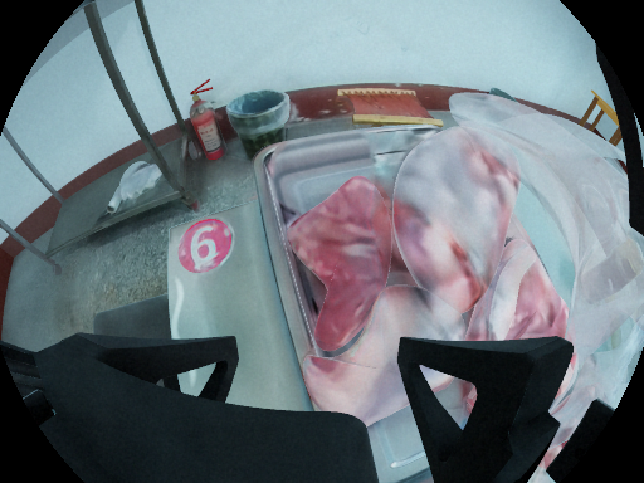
Which of these two is further from the camera: the clear plastic bag at (562,149), the fire extinguisher at (214,151)? Tell me briefly.
Answer: The fire extinguisher, I'd say.
Which is farther out, the red meat chunk at (341,227) or the bin at (254,115)? Tell me briefly.
Answer: The bin is further.
Calculate the distance from the white bag at (140,177) to pixel (389,354). (in cm) Tell me briefly.
Answer: roughly 98.8 cm
please estimate depth for the white bag at (140,177)
(in cm) Tell me briefly.
Answer: The camera is 69.3 cm from the white bag at (140,177).
Less than 30 cm between the lens and pixel (521,287)?
Answer: yep
Ranking pixel (347,393) and pixel (450,287) by distance from the camera, which comes out farther? Tell me briefly.
Answer: Pixel (450,287), it's more distant.
Pixel (213,141) — depth in cm? Tell me briefly.
Answer: About 88.8 cm from the camera.
